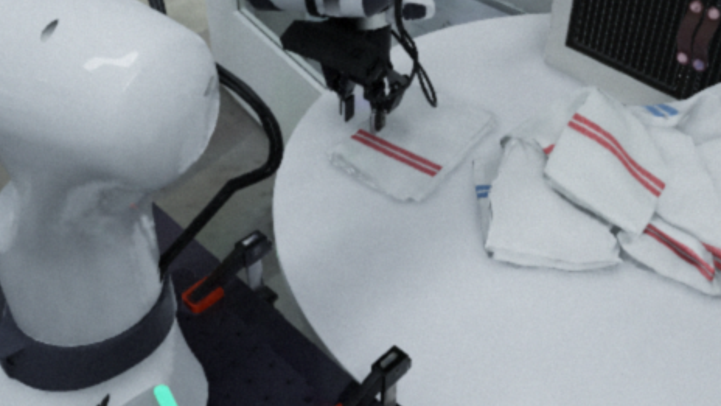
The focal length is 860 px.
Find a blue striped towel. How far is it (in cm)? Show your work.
Position in the image: (566, 241)
Endpoints: (537, 144), (555, 268)
Span in the image = √((555 - 537)² + (268 - 144)²) = 125 px
Actual span ≈ 15.3 cm
Distance = focal length × actual span / span in the image = 860 × 15.3 / 125 = 105.3 cm
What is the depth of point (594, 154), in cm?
102.3
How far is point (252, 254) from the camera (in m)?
0.883
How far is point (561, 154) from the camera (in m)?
1.031
